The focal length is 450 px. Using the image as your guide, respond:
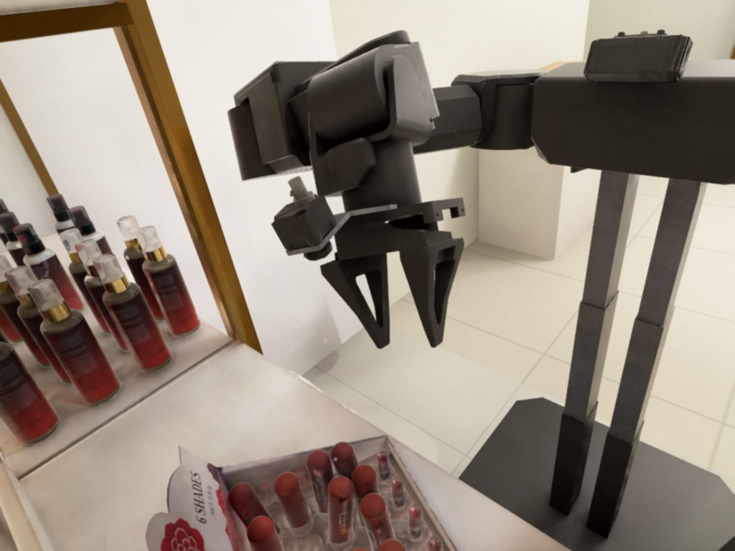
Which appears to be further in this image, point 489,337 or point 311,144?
point 489,337

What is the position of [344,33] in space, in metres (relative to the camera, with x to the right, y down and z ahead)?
(-0.087, -0.928, 1.735)

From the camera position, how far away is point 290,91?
458 millimetres

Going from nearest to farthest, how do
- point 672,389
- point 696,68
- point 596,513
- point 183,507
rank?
1. point 183,507
2. point 696,68
3. point 596,513
4. point 672,389

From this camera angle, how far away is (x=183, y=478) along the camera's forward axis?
34.7cm

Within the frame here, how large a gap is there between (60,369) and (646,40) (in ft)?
2.730

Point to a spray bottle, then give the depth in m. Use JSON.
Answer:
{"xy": [124, 300], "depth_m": 0.598}

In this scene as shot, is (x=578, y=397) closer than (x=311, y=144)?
No

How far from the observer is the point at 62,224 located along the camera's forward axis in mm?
877

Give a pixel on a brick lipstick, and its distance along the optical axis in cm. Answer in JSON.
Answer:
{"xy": [340, 504], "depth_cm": 37.7}

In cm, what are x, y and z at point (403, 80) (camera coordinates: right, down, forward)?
(2.3, -12.9, 29.9)

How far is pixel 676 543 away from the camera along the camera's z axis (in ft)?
3.544

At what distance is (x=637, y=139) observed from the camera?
0.555 meters

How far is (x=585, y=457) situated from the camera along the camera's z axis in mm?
1111

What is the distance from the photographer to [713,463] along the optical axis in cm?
148.8

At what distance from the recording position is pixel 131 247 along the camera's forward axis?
710mm

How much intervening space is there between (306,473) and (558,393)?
1621mm

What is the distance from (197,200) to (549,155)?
19.00 inches

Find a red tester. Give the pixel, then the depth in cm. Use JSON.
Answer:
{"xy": [415, 518], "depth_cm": 38.2}

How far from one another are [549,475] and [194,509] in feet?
3.919
